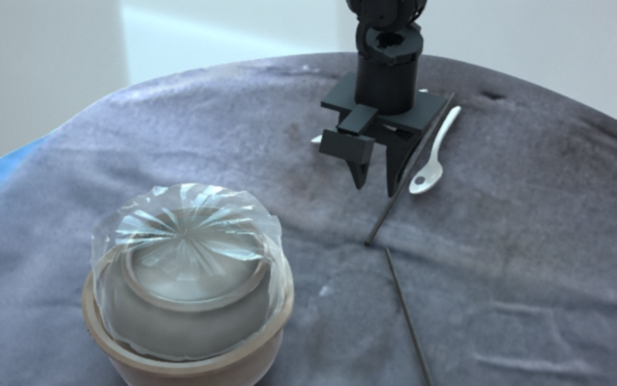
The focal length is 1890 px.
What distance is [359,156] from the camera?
169.7cm

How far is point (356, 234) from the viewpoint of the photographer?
1.839 metres

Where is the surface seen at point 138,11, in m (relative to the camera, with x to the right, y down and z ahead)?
(-0.280, -0.299, 3.118)

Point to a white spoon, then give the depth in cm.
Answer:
(431, 179), 189.2 cm

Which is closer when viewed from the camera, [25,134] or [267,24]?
[25,134]

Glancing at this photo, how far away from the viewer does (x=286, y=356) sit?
1.723 meters

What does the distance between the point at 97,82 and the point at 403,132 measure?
50.88 inches

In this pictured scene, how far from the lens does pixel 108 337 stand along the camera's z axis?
162.5 cm

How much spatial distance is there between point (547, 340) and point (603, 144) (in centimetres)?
28.4

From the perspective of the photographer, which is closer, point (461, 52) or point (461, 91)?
point (461, 91)

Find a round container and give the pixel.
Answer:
(205, 278)

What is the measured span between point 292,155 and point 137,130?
6.62 inches

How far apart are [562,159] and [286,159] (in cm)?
27.9

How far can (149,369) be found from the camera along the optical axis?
159.7cm

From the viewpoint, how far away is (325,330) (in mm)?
1746

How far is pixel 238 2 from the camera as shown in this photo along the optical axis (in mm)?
3127

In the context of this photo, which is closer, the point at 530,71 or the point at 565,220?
the point at 565,220

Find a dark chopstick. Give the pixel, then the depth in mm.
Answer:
(392, 201), 1865 mm

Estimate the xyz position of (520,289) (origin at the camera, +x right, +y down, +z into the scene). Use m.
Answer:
(0.199, 0.090, 1.777)

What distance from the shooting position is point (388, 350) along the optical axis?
1.724 metres
